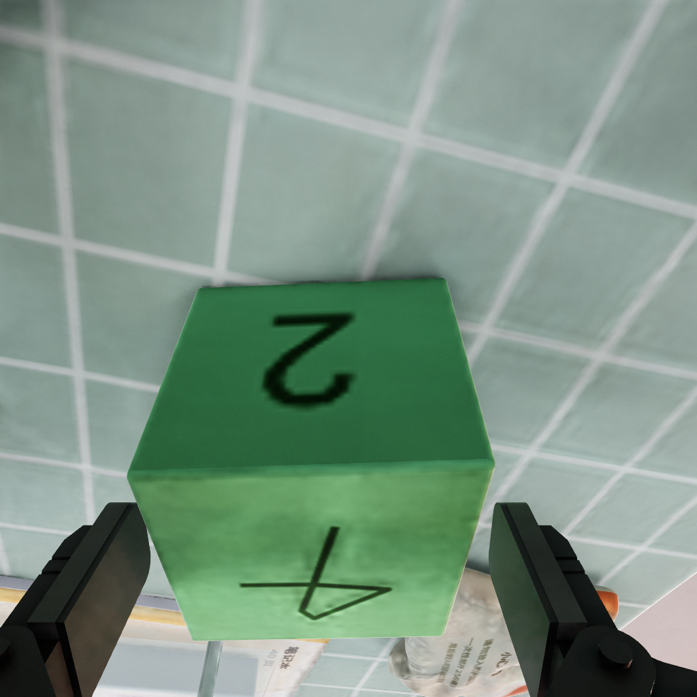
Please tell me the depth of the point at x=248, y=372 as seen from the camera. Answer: 4.6 inches
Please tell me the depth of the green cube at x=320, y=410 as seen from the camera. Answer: 4.3 inches
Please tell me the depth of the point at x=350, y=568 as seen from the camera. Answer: 4.7 inches
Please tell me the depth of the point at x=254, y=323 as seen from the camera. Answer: 5.2 inches
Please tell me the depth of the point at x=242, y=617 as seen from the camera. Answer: 5.2 inches
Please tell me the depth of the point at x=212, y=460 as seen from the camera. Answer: 3.9 inches
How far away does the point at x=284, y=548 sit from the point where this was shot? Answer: 4.5 inches
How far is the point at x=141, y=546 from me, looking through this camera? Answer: 5.1 inches
